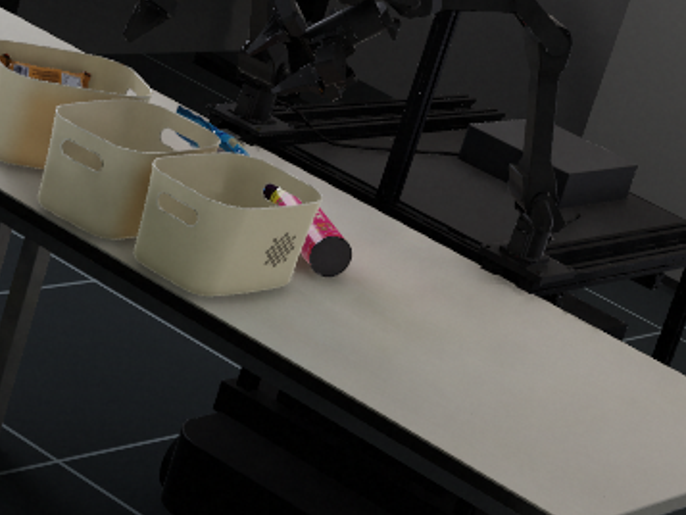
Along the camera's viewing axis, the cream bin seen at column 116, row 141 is 3.9 m out.
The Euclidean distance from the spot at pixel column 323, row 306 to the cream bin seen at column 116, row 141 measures 0.4 m.
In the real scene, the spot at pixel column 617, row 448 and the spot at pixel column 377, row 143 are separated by 1.2 m, point to point.
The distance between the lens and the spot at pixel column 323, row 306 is 3.8 m.
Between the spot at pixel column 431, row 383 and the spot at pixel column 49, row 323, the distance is 2.0 m.
